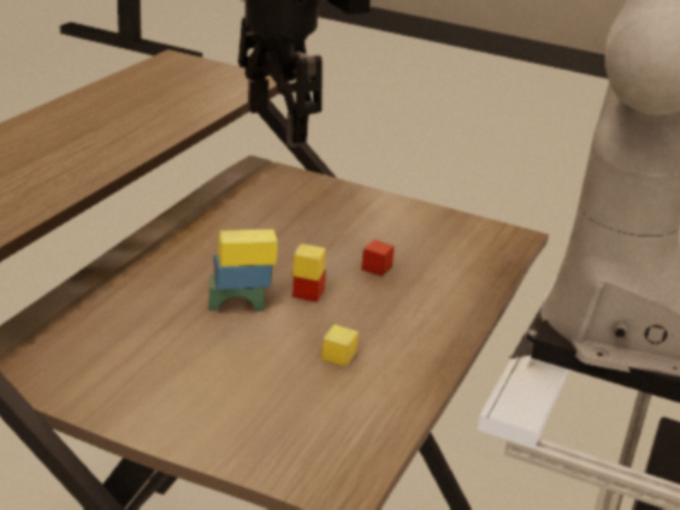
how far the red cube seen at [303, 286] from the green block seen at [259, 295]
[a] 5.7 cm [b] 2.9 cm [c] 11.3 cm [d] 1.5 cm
a

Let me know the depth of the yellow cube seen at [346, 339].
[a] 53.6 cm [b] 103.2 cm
b

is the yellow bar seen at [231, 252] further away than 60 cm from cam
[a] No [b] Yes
b

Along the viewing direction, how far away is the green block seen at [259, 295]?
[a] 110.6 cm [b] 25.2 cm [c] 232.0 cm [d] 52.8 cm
a

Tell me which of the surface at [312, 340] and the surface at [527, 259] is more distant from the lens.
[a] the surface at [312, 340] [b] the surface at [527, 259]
b

